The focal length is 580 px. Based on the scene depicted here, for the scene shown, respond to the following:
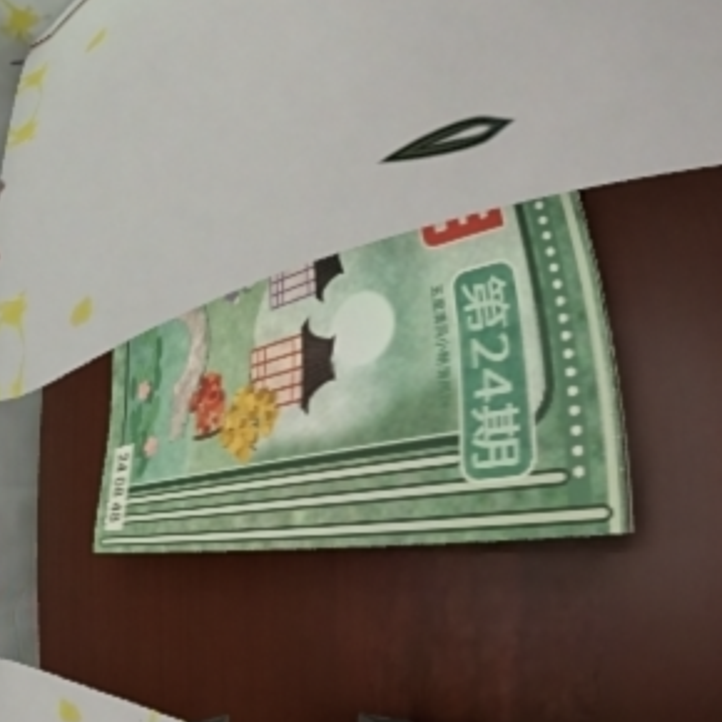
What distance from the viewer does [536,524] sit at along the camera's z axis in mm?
172

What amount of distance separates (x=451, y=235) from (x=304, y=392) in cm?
9.1

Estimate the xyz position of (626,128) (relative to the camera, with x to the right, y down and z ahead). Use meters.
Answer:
(0.090, -0.082, 0.175)

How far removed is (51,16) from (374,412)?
0.539 m

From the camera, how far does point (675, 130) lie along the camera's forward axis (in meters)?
0.166

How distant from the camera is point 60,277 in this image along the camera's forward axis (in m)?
0.357

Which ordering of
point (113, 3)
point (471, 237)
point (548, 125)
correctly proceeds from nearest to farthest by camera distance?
point (548, 125) < point (471, 237) < point (113, 3)

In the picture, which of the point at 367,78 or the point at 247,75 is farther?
the point at 247,75

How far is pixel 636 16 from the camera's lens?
17.8cm

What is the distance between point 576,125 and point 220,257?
0.535 feet

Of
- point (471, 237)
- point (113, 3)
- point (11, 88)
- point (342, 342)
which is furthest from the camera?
point (11, 88)

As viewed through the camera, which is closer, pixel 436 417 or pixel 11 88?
pixel 436 417

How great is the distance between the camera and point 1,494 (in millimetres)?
383

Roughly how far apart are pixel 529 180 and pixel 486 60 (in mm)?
58

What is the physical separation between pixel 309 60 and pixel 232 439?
0.186 metres

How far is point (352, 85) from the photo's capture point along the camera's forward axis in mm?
240

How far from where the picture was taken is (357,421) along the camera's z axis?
0.227 metres

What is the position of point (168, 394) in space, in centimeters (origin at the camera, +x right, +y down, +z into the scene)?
(-10.5, 1.7, 30.7)

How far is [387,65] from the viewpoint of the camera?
0.232 metres

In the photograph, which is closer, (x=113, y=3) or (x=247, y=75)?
(x=247, y=75)

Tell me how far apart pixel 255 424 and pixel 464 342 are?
104 millimetres

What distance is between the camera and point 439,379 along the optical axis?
0.214 m

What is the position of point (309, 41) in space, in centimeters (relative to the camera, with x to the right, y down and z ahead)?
(-1.8, -15.9, 25.9)
